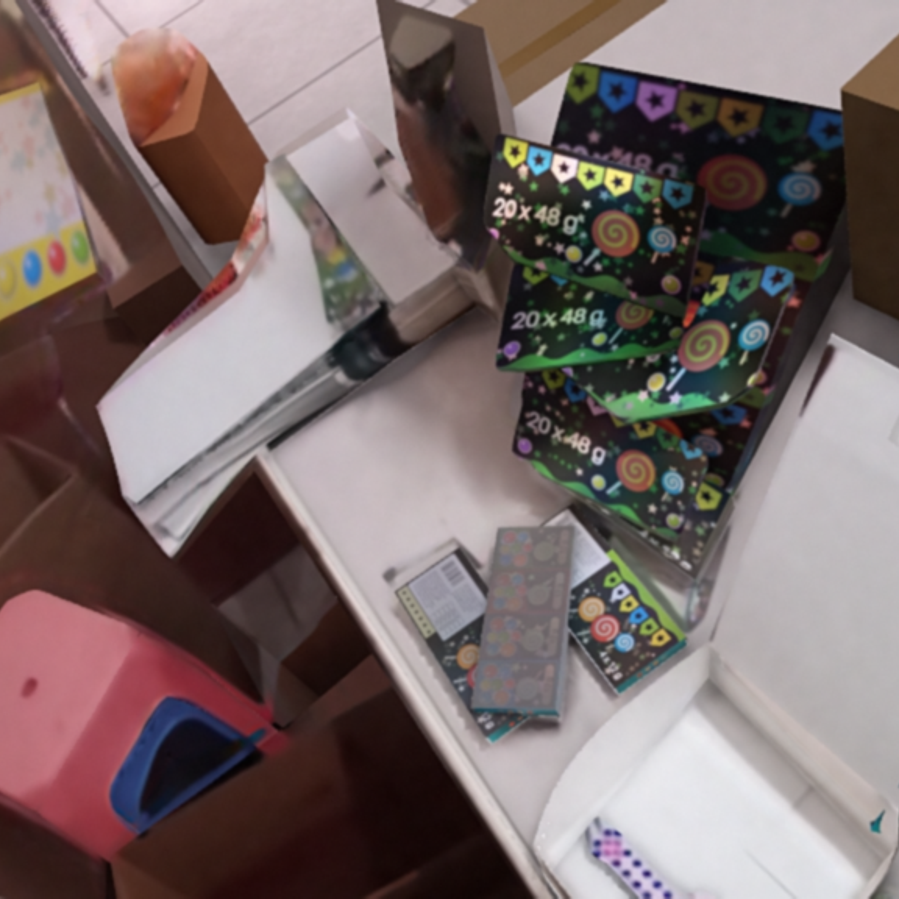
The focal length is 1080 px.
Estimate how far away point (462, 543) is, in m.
1.111
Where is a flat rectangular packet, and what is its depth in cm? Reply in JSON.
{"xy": [545, 568], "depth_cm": 103.1}
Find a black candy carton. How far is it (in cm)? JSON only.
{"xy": [645, 234], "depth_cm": 99.5}
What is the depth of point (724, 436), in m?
1.045
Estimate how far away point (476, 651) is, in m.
1.013
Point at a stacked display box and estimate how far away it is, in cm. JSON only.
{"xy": [689, 381], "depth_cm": 98.9}
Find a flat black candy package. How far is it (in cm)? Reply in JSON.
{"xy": [607, 631], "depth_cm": 98.6}
